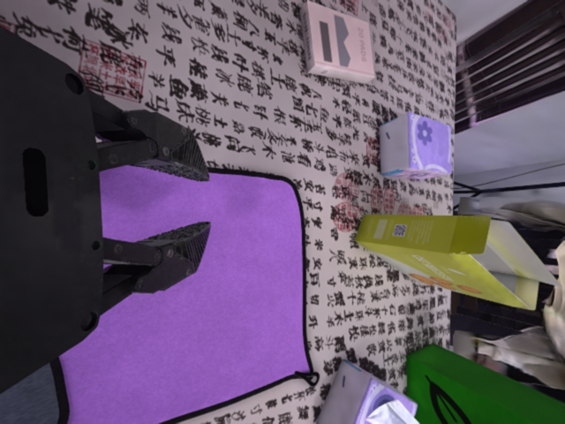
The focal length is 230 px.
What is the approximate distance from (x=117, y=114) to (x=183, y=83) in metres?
0.20

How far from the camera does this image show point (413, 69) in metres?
0.49

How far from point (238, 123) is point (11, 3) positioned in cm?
21.4

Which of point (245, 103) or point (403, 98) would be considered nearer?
point (245, 103)

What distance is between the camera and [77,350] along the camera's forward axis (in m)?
0.21

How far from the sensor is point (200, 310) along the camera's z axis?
0.27m

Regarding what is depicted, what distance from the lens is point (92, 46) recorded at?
0.23 metres

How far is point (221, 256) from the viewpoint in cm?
27.9

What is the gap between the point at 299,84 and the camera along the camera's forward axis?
34.7cm

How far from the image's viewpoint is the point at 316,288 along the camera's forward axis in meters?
0.35

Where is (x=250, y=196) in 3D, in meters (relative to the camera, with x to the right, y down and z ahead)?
(-0.041, -0.020, 0.300)

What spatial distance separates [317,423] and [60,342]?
1.317 ft

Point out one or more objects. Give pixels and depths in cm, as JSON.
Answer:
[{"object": "purple tissue pack", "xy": [413, 145], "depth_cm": 37.7}, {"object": "yellow green snack box", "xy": [459, 251], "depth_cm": 25.7}]

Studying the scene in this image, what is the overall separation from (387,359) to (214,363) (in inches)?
12.54

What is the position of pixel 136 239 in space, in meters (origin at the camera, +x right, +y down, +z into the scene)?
(-0.149, 0.028, 0.238)

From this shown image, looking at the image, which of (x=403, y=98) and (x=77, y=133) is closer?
(x=77, y=133)

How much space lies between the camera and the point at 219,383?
10.77 inches

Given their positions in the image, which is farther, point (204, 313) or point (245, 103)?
point (245, 103)
